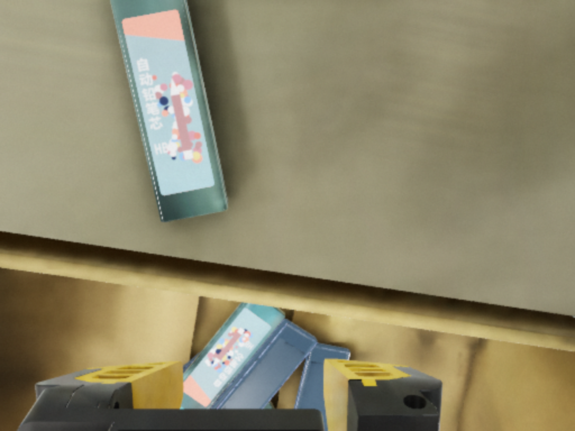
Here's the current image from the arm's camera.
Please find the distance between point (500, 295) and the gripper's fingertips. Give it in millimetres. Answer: ~141 mm
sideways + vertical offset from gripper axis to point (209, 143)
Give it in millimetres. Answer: Left: 22 mm, up: 86 mm
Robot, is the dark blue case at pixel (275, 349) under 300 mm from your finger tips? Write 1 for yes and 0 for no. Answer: 1
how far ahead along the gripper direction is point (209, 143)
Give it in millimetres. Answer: ~51 mm
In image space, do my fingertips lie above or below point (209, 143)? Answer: Below
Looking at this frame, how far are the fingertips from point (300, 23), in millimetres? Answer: ~157 mm
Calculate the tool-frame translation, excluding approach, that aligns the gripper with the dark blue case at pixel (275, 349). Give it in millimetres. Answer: Right: 4 mm, down: 68 mm
